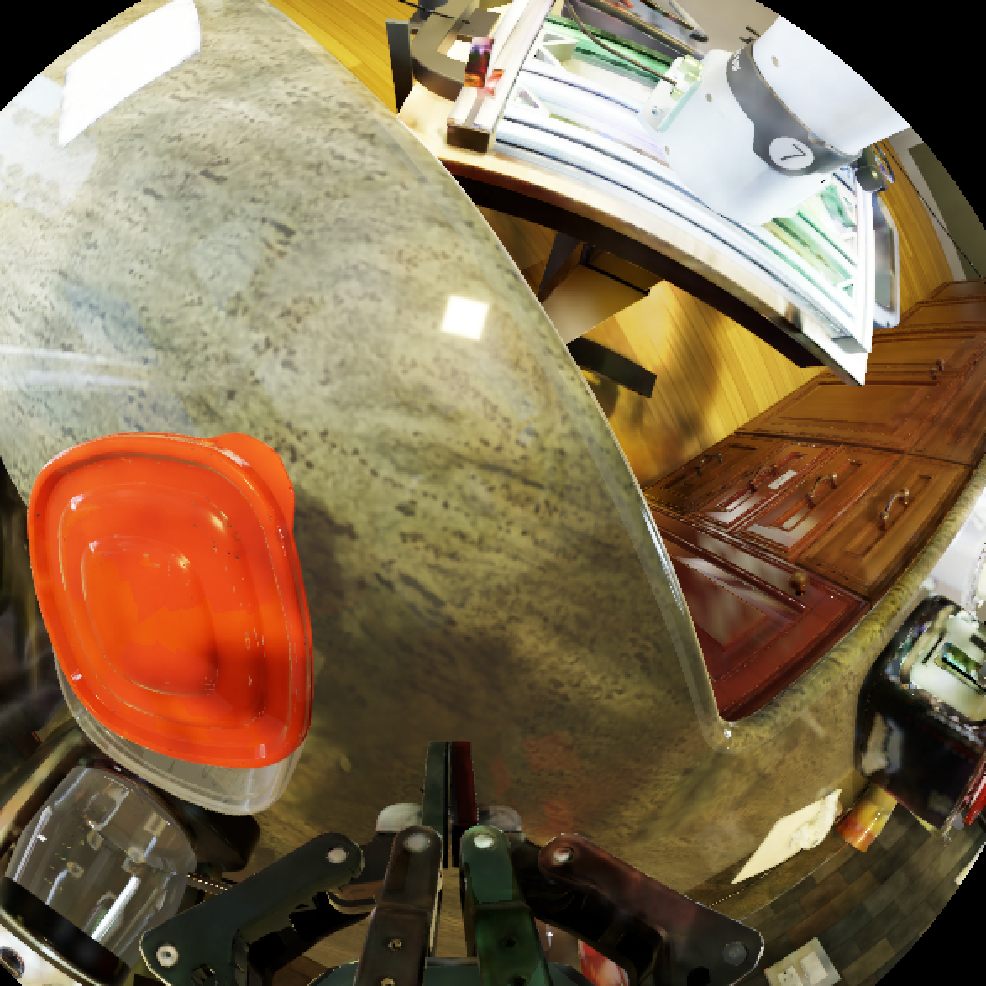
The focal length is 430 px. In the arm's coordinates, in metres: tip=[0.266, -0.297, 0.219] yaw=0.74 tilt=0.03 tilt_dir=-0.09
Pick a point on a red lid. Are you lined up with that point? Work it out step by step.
Red lid: at (145, 632)
Spot straight below the gripper: (444, 609)
Gap right in the picture: about -0.129 m
Gap up in the picture: about 0.027 m (measured parallel to the ground, though from here the point appears below the landing spot)
Picture right, in the arm's axes = (cos(yaw), sin(yaw)) = (cos(0.74), sin(0.74)) = (0.738, 0.674)
Picture up, in the arm's axes = (-sin(yaw), cos(yaw)) = (-0.674, 0.738)
Move = gap right * picture right + gap up * picture up = -0.129 * (0.738, 0.674) + 0.027 * (-0.674, 0.738) = (-0.113, -0.067) m
New position = tip + move = (0.266, -0.297) + (-0.113, -0.067) = (0.153, -0.364) m
Distance to move = sqrt((-0.113)^2 + (-0.067)^2) = 0.131 m
Lined up (within 0.02 m)? 0.131 >= 0.02, so no
